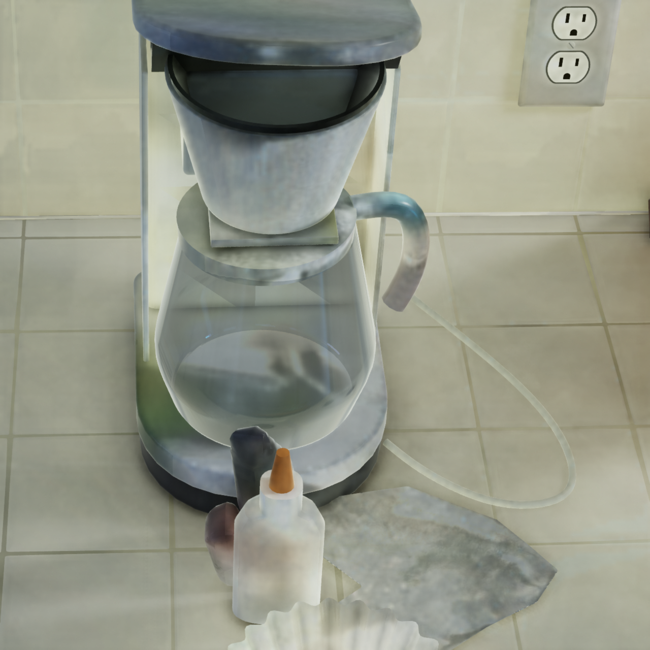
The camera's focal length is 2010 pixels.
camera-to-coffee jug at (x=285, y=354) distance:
1.28 meters
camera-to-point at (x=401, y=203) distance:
1.30 meters
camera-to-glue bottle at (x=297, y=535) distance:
1.23 meters
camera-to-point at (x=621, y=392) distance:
1.47 meters
